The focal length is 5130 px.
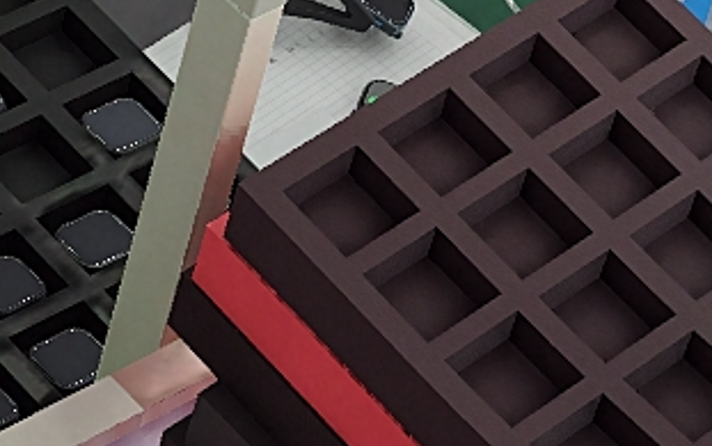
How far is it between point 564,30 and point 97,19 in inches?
19.33

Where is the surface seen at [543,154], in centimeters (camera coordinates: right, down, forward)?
(9.6, -3.5, 262.7)

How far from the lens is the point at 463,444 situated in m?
2.488

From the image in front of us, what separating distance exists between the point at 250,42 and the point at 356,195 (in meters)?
0.099

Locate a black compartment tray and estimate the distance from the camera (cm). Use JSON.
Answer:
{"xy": [642, 314], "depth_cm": 258.6}

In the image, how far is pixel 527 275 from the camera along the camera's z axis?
2.592 meters

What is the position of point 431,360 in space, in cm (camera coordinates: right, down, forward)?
(3.7, 6.7, 250.5)

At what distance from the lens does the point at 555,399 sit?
250.3 cm

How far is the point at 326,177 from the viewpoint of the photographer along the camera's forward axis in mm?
2598

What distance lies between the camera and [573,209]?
8.540 ft

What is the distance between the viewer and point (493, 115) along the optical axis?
2639mm

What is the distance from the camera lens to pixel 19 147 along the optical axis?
304.7 cm

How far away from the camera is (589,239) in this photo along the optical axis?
259.0 centimetres
